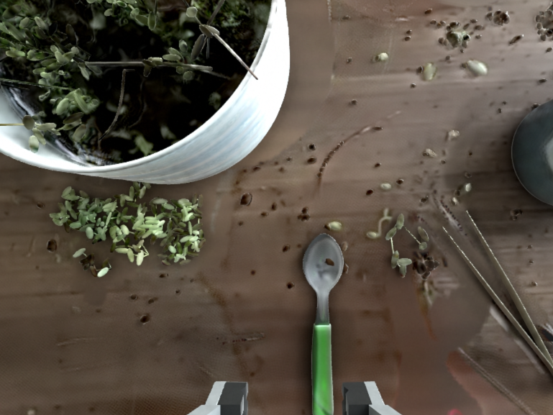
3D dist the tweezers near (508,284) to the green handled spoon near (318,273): 138mm
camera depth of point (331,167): 220mm
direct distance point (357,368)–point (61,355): 223mm
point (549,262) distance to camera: 211mm
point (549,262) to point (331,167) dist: 178mm
